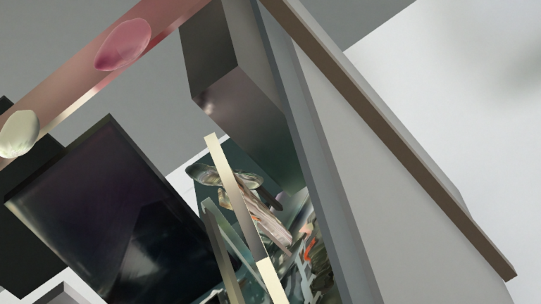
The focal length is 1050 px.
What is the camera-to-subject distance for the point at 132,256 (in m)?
3.247

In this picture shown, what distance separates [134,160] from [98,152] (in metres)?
0.108

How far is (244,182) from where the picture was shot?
10.484 ft

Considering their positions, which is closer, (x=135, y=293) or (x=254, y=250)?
(x=254, y=250)

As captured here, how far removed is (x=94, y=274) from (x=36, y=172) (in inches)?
15.27

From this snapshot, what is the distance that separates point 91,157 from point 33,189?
19.9 cm

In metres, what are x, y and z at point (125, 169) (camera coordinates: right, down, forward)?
(-0.428, 0.051, 3.105)

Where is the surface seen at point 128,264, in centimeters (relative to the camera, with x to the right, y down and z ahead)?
(-44.0, 34.9, 326.0)

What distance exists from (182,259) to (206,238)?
0.105m

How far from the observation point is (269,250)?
3274 mm

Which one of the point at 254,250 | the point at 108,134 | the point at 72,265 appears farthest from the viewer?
the point at 72,265

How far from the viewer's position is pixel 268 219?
3.176 m

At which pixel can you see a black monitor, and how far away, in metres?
(112, 187), 3.127 metres

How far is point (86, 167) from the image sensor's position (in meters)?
3.085

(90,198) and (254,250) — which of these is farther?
(90,198)

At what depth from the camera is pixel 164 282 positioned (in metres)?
3.309

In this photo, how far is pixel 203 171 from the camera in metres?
3.156

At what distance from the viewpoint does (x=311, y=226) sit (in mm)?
3144
